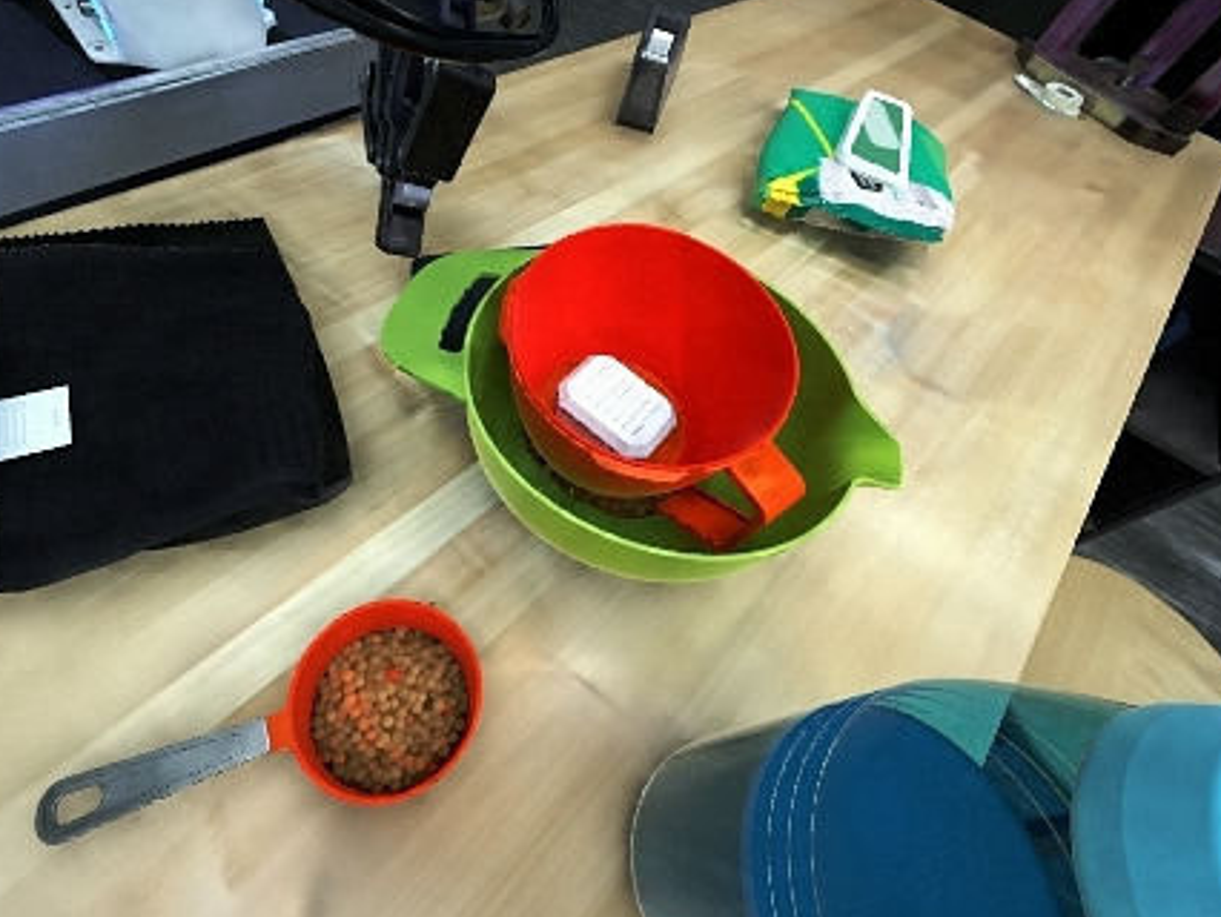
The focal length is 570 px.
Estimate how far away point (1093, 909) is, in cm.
7.9
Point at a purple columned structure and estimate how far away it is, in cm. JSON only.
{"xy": [1093, 81], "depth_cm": 77.0}
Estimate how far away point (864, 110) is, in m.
0.530
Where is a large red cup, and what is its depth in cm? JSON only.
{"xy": [712, 322], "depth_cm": 31.6}
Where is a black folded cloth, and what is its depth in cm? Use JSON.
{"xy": [133, 419], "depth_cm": 26.8}
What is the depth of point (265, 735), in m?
0.210
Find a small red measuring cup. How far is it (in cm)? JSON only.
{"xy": [394, 723], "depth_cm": 24.3}
